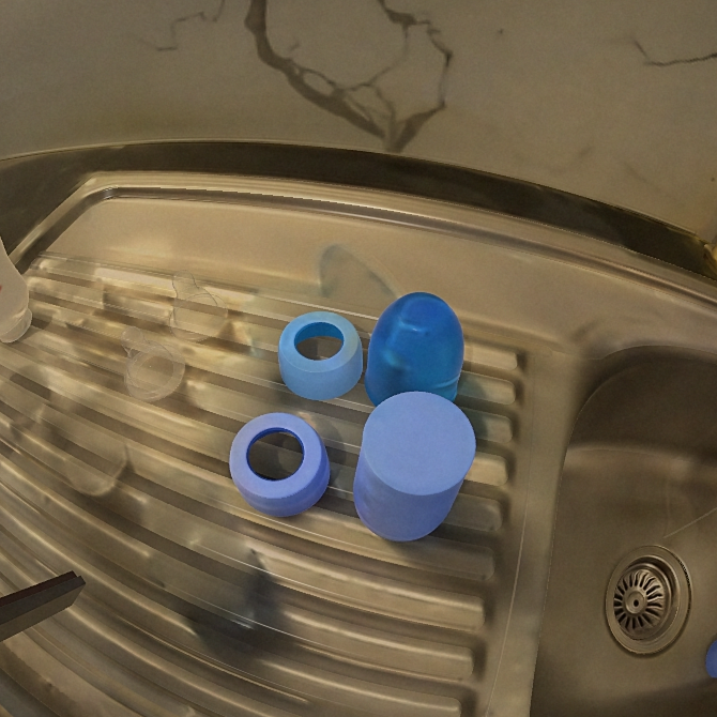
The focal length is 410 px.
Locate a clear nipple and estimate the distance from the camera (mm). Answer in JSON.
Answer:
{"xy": [198, 324], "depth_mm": 226}

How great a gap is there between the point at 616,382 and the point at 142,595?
0.298 meters

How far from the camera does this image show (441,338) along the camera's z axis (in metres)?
0.166

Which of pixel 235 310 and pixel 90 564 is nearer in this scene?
pixel 90 564

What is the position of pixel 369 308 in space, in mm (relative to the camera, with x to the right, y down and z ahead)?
(7, -30, 244)

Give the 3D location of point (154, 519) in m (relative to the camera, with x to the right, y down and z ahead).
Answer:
(-0.095, 0.075, 0.166)

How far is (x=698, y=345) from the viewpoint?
23.2cm

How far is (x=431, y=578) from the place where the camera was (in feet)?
0.512

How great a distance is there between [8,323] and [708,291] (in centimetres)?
53.6

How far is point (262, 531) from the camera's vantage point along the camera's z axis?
0.168 meters

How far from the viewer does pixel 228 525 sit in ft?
0.553

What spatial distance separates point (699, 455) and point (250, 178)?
51.3 cm

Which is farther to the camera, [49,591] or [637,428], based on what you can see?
[637,428]

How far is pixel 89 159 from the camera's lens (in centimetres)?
39.5

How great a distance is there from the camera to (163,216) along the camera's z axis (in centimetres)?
31.4

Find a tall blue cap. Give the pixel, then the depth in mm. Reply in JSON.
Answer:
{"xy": [413, 426], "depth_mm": 130}

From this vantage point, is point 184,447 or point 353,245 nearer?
point 184,447

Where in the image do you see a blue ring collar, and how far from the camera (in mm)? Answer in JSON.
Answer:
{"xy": [294, 496], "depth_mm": 157}

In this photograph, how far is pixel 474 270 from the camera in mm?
269

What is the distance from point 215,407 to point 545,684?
1.089 feet
